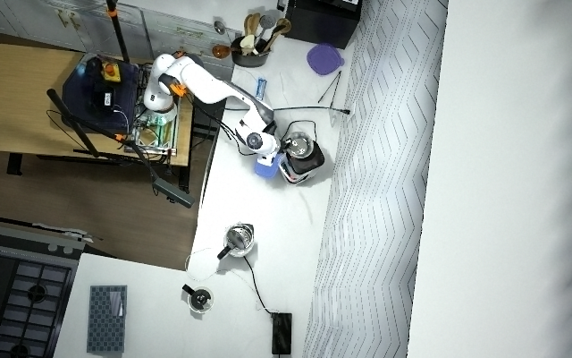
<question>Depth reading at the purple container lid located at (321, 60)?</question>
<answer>Close to 278 centimeters.</answer>
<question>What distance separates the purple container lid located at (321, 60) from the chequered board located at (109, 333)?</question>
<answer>I'd say 175 centimeters.</answer>
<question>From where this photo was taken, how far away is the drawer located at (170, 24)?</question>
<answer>Depth: 292 centimeters.</answer>
